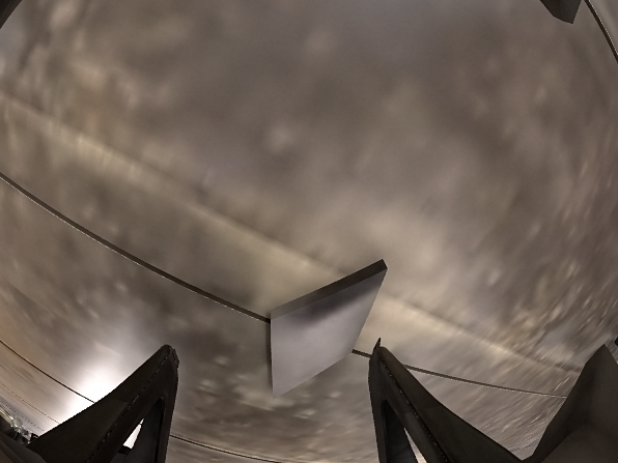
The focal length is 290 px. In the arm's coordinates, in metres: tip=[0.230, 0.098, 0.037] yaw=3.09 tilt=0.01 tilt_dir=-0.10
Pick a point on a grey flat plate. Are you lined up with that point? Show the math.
Grey flat plate: at (313, 331)
Where the gripper would land: (274, 343)
Error right in the image ~ 0.015 m
Error up in the image ~ 0.008 m
Image right, in the arm's axes = (cos(yaw), sin(yaw)) = (cos(3.09), sin(3.09)) = (-0.999, 0.052)
Image up, in the arm's axes = (-sin(yaw), cos(yaw)) = (-0.052, -0.999)
Move = error right * image right + error up * image up = 0.015 * (-0.999, 0.052) + 0.008 * (-0.052, -0.999) = (-0.015, -0.007) m
Target = tip + move = (0.230, 0.098) + (-0.015, -0.007) = (0.215, 0.091) m
Distance to move = sqrt((-0.015)**2 + (-0.007)**2) = 0.017 m
Lined up (within 0.02 m)? 0.017 < 0.02, so yes
